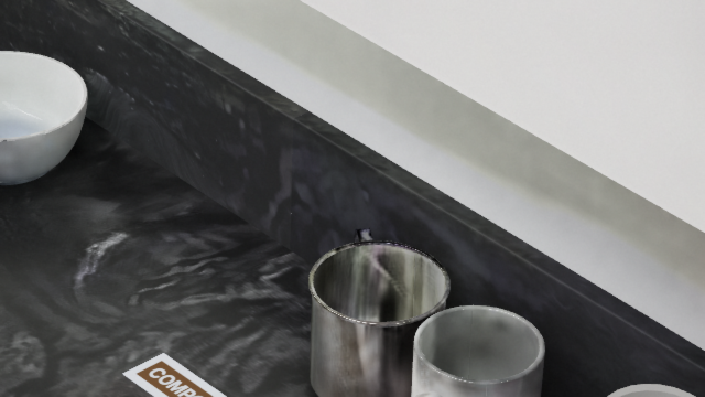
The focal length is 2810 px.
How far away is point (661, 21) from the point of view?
106.1 cm

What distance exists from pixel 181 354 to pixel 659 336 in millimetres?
320

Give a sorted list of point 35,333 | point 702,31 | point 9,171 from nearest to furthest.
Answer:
point 702,31 → point 35,333 → point 9,171

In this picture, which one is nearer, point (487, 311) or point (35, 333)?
point (487, 311)

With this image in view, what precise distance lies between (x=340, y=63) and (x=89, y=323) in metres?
0.231

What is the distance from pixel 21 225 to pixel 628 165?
84.9 cm

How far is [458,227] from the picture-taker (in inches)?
67.99

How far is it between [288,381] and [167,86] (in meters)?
0.261

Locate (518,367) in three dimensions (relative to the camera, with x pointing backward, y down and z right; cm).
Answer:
(-167.5, 10.1, 9.9)

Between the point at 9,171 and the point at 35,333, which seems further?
the point at 9,171

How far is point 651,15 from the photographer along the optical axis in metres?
1.064

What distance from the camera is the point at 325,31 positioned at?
1779 millimetres

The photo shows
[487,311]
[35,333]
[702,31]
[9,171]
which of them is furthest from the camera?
[9,171]

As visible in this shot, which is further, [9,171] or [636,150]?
[9,171]

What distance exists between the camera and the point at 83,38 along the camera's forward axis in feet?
6.457

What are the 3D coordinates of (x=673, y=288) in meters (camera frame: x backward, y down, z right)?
(-1.621, 0.052, 0.185)

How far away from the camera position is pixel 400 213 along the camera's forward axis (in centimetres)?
176.6

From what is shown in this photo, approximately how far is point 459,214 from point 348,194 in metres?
0.099

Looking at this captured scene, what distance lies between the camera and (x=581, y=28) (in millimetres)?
1096

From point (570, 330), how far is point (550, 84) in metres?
0.576

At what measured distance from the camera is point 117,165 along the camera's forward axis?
1951 mm

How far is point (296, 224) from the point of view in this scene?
6.087 ft

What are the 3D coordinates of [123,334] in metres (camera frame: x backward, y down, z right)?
(-1.788, 0.087, -0.146)
